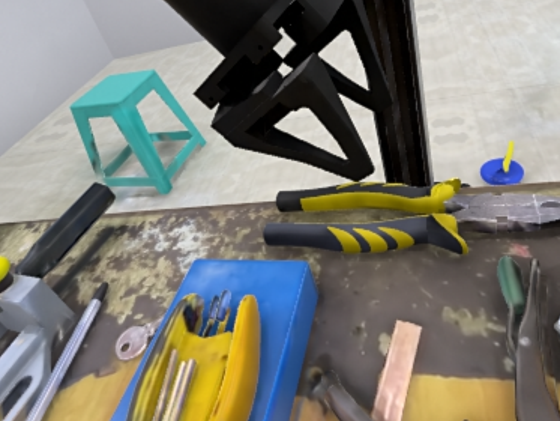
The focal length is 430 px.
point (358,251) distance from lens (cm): 28.8
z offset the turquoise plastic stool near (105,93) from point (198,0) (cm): 158.8
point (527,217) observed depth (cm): 25.8
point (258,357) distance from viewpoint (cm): 22.2
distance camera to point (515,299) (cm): 22.9
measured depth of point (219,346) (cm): 22.0
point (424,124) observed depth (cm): 89.5
